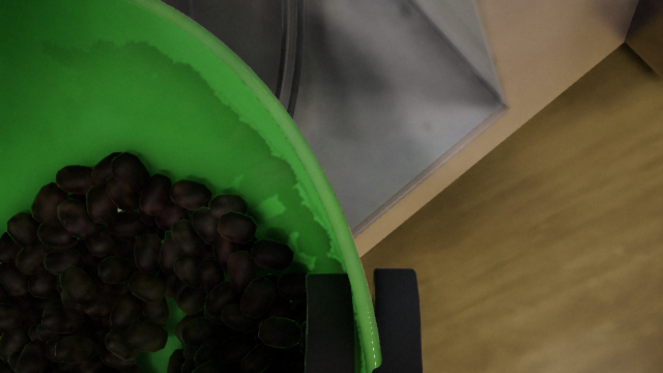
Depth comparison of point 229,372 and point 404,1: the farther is point 404,1.
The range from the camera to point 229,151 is 15.1 centimeters.
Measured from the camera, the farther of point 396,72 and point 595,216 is point 595,216.
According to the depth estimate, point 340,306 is 9.8 centimeters from the camera.
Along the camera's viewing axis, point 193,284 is 16.3 centimeters out.
